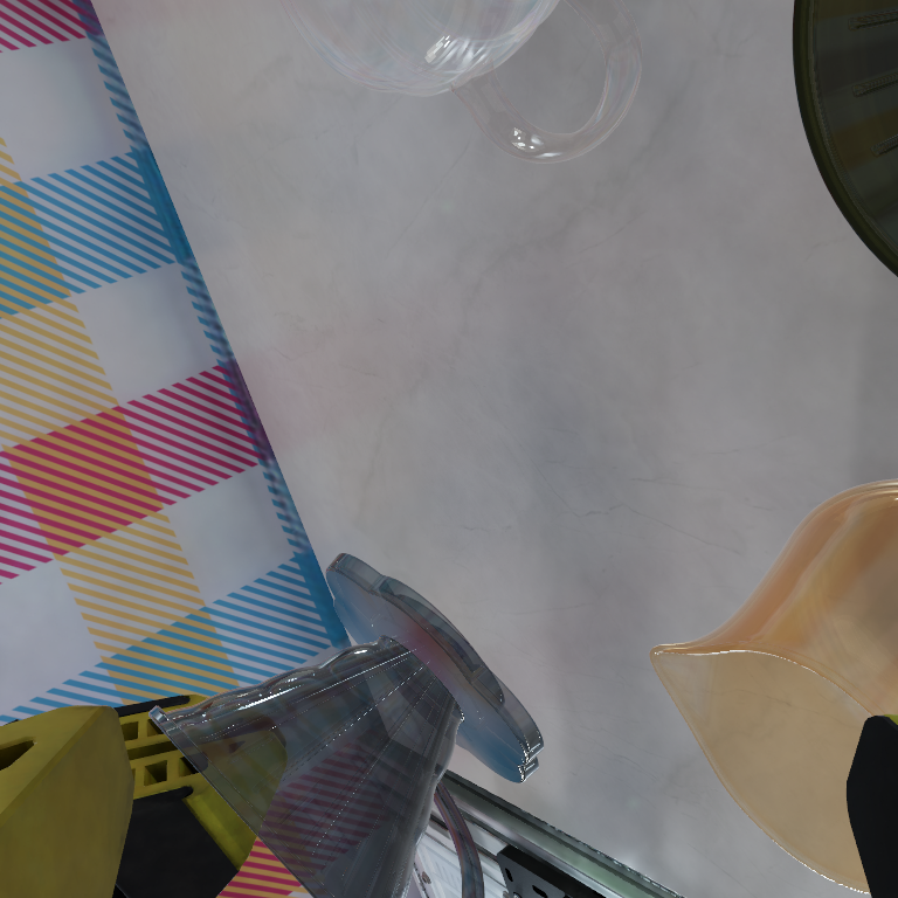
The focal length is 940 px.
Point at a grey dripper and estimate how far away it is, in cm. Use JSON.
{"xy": [408, 686], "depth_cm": 28.9}
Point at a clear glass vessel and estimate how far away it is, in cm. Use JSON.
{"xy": [444, 41], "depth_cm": 23.6}
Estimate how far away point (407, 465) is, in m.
0.547
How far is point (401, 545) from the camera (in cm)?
59.7
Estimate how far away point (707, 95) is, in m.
0.290
